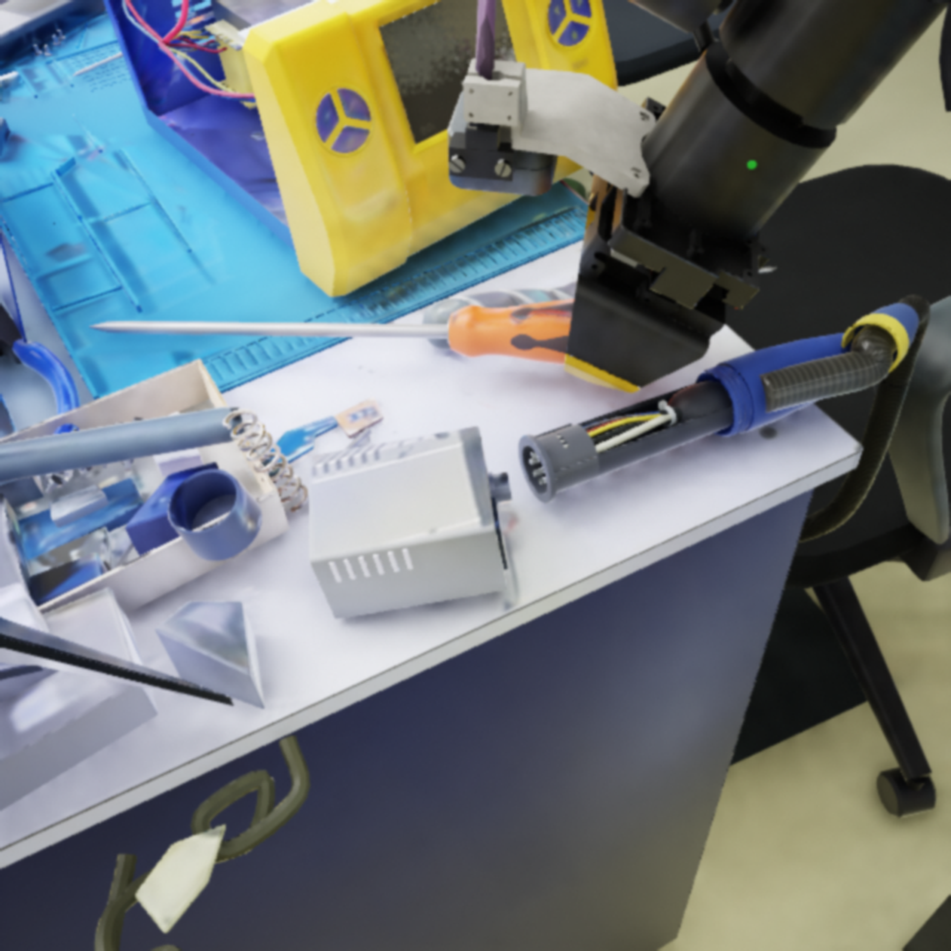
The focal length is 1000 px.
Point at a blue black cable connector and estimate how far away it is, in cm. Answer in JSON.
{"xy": [641, 427], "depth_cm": 41.9}
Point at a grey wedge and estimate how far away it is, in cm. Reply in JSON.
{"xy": [223, 642], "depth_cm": 36.2}
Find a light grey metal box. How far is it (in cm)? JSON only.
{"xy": [381, 520], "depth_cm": 37.4}
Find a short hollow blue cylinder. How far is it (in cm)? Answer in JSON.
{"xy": [193, 498], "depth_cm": 40.4}
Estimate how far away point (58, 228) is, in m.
0.591
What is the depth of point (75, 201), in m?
0.609
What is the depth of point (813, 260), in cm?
98.0
